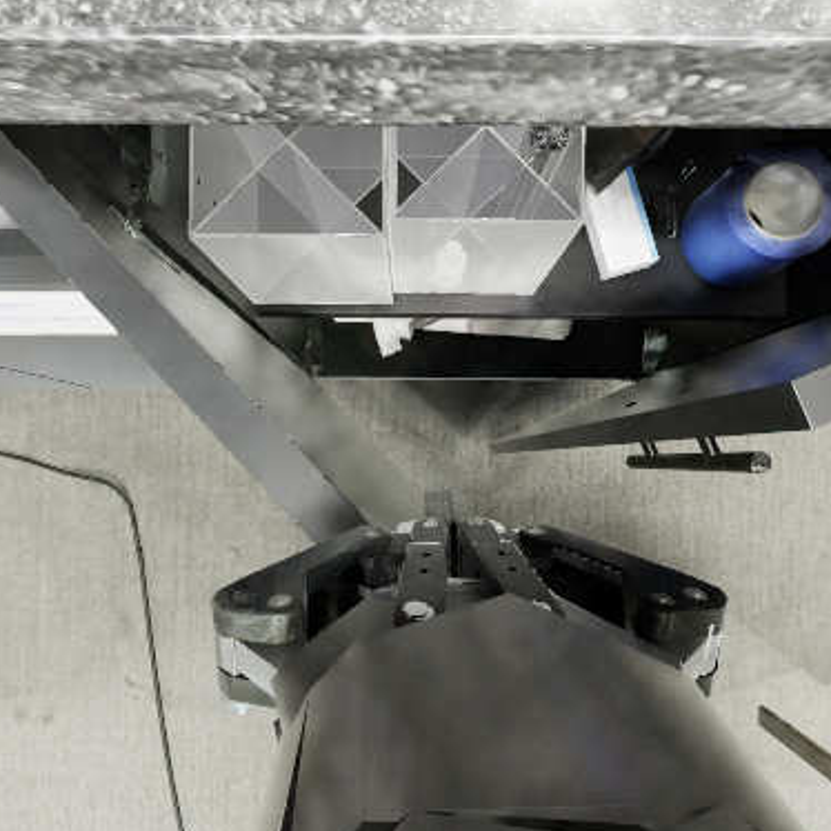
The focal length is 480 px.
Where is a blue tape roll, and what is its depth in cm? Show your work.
Pixel: (809, 192)
Edges: (734, 164), (787, 264)
Span in pixels = sqrt((787 - 734)**2 + (264 - 164)**2) = 113 px
Actual span ~ 10.5 cm
Depth = focal length * actual span / span in pixels = 480 * 10.5 / 113 = 44.6 cm
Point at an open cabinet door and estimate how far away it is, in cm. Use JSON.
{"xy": [234, 405], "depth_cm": 17.2}
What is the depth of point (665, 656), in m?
0.098
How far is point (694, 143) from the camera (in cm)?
51.9
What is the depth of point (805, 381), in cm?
17.3
